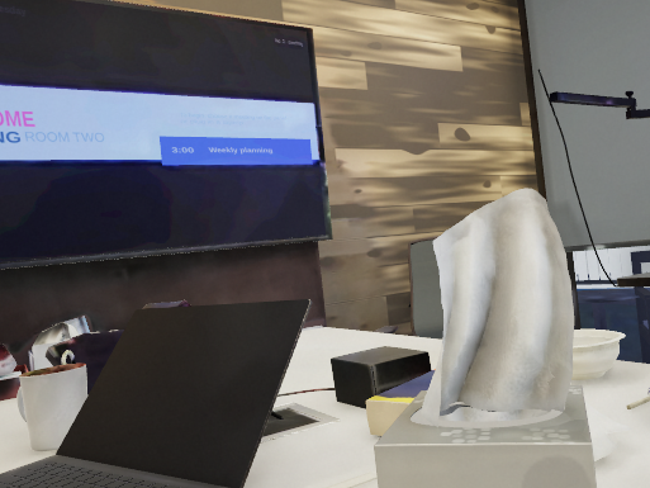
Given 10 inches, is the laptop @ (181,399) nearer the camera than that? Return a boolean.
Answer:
false
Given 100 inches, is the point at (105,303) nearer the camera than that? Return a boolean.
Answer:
true
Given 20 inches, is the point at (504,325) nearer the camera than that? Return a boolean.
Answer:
true
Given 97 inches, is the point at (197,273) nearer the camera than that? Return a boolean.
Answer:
true
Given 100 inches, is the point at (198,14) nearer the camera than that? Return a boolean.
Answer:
true
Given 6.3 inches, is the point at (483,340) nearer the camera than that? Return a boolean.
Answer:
false
